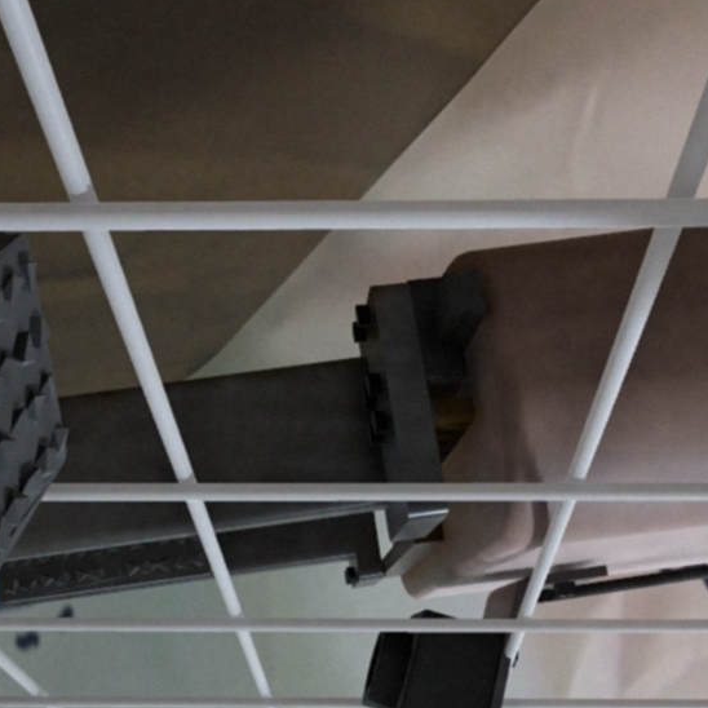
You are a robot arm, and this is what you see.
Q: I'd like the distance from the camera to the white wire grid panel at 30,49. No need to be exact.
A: ~6 centimetres
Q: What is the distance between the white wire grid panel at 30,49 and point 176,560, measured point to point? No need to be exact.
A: ~17 centimetres
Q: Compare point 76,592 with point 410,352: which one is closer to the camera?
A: point 410,352
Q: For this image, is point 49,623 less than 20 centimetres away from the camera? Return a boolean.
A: true
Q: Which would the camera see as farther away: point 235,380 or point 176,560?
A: point 176,560
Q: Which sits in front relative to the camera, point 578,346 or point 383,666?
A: point 578,346
